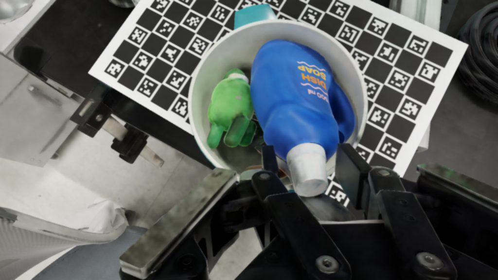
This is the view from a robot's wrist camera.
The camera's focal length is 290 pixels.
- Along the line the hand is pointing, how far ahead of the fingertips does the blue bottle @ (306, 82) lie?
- 1.6 inches
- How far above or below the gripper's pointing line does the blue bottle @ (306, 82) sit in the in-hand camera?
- up by 1.5 inches
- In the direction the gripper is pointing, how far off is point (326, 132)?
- 0.2 inches
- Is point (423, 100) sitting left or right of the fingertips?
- right
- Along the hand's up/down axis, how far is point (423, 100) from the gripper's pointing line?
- up by 0.6 inches
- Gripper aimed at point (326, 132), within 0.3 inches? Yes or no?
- no
